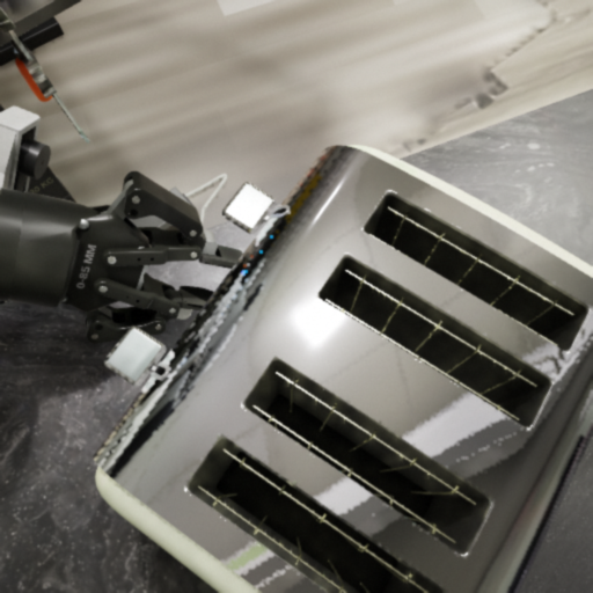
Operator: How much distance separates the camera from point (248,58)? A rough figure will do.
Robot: 160cm
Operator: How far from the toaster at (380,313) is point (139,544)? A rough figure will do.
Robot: 26cm
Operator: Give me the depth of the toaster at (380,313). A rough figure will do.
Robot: 36cm
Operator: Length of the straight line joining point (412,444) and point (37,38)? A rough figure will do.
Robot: 171cm
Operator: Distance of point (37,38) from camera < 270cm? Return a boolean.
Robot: True
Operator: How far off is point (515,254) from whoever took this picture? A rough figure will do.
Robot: 32cm
